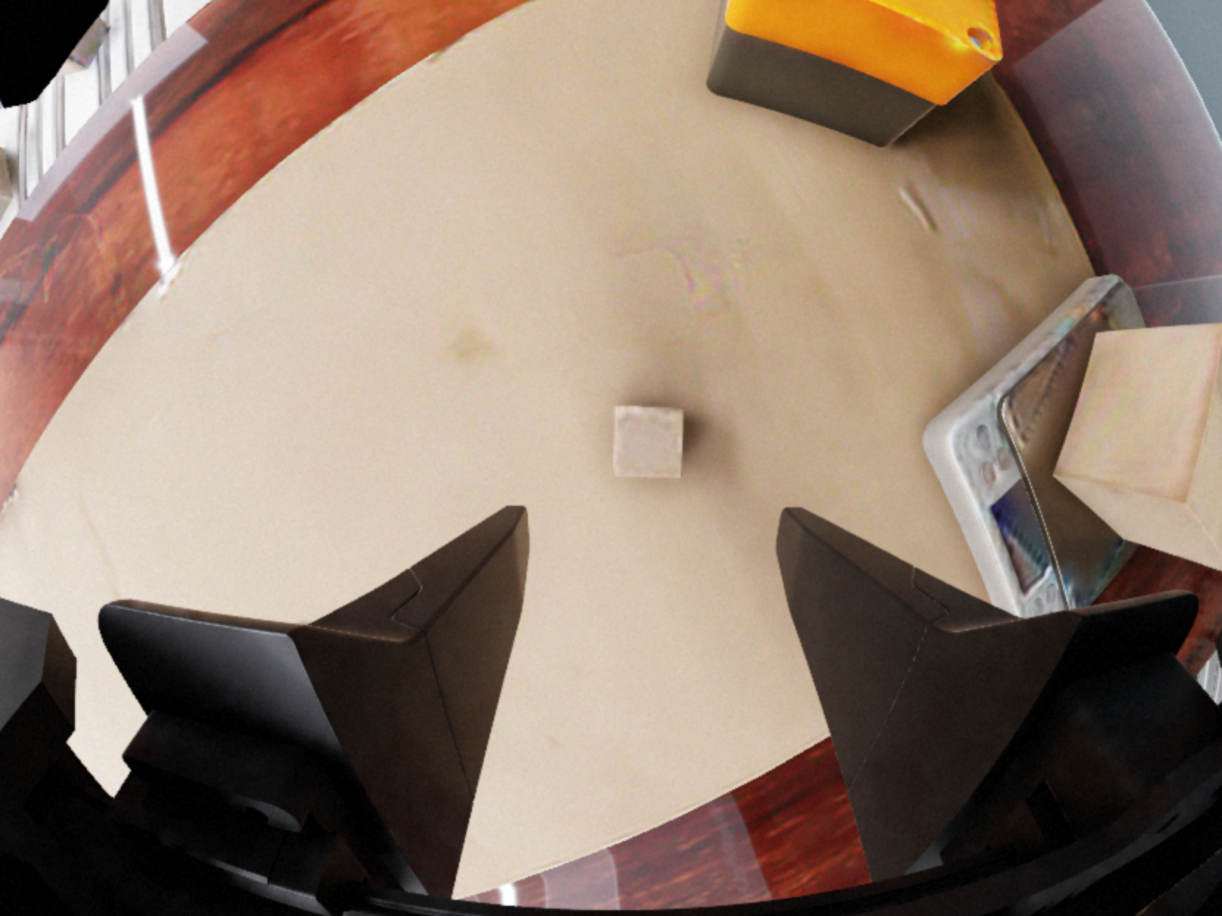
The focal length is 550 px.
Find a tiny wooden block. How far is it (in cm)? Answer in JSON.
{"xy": [637, 452], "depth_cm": 14.6}
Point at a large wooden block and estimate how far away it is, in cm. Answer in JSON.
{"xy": [1200, 428], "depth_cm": 8.8}
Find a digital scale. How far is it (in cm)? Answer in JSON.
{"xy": [1022, 515], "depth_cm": 15.3}
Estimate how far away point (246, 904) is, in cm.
3.4
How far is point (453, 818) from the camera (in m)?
0.07
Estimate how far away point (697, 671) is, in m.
0.18
